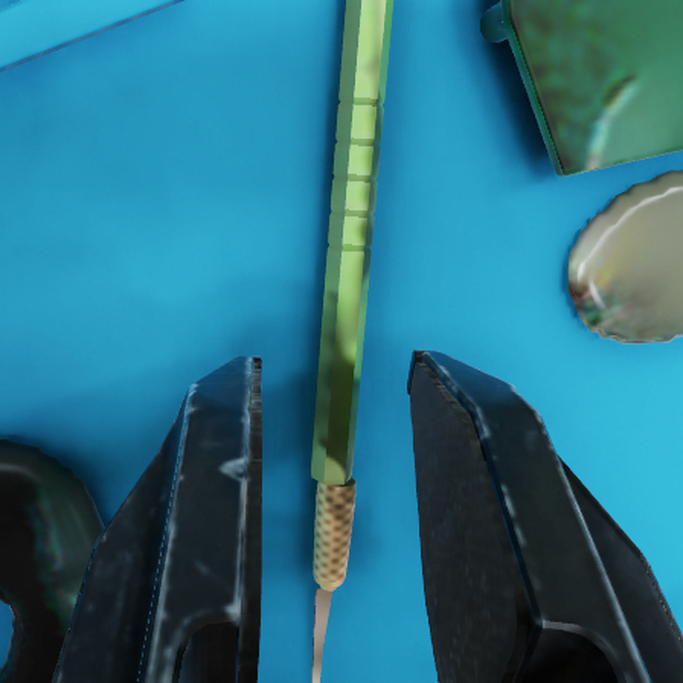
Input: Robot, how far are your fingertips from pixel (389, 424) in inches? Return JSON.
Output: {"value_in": 1.0}
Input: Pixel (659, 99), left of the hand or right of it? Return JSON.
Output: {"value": "right"}
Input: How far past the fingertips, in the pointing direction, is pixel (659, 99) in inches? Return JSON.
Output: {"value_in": 0.9}
